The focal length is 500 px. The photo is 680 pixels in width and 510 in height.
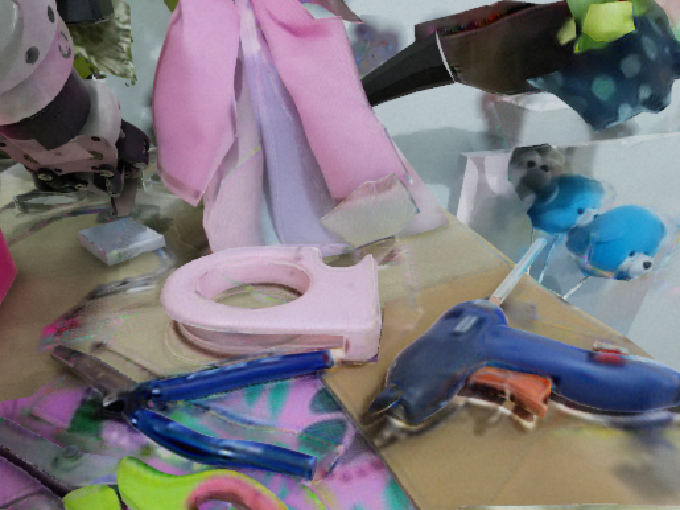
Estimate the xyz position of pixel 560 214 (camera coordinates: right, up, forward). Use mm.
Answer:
(299, 53, 735)

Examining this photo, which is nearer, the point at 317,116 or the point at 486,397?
the point at 486,397

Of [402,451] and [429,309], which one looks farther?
[429,309]

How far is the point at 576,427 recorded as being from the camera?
25.0 cm

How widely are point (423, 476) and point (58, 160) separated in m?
0.286

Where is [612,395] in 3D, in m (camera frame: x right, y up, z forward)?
(0.126, -0.067, 0.246)

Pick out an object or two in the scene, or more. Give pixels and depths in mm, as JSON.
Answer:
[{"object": "light pink tape cutter", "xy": [336, 315], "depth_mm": 285}, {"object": "blue glue gun", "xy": [512, 371], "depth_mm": 260}]

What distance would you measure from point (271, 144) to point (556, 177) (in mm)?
529

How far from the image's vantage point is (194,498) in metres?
0.194

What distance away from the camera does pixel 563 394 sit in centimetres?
25.5

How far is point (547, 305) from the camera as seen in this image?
34.3 centimetres

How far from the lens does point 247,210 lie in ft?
1.222

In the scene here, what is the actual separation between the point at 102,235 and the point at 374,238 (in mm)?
217

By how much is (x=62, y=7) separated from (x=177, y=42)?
0.275 feet

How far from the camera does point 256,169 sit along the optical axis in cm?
36.0

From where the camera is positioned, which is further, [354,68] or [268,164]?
[268,164]

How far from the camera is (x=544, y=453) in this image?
9.23 inches

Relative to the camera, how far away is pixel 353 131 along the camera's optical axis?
0.331 m
